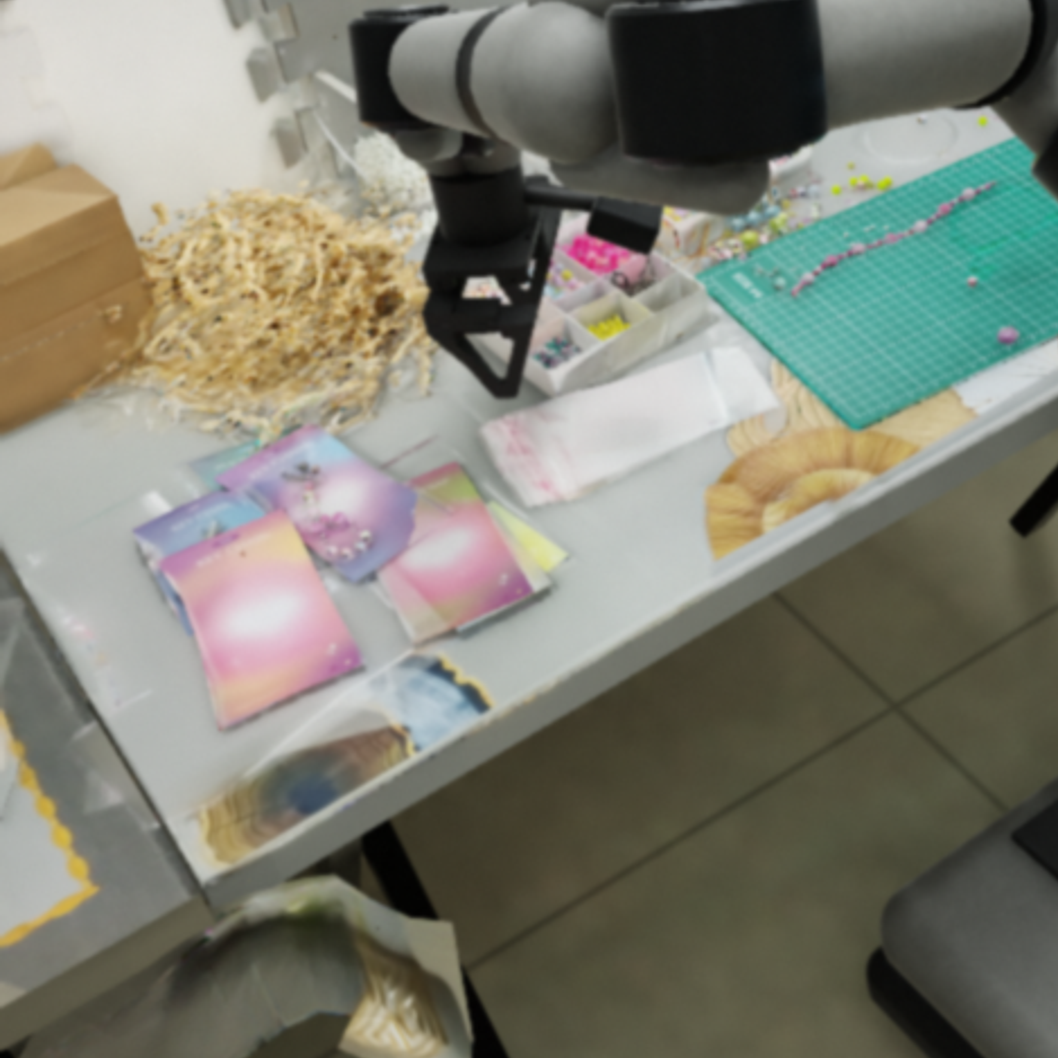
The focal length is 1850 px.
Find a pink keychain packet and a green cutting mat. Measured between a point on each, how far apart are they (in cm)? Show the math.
Pink keychain packet: at (251, 614), depth ≈ 113.9 cm
Green cutting mat: at (901, 355), depth ≈ 125.8 cm
Gap in the image plane ≈ 44.5 cm
Depth gap = 125.8 − 113.9 = 11.9 cm
Straight-line distance = √(gap in the image plane² + depth gap²) = √(44.5² + 11.9²) = 46.1 cm
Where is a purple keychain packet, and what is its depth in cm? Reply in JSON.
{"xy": [371, 526], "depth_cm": 119.0}
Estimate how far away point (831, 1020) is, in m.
1.726
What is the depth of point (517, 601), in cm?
112.1
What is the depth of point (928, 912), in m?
1.559
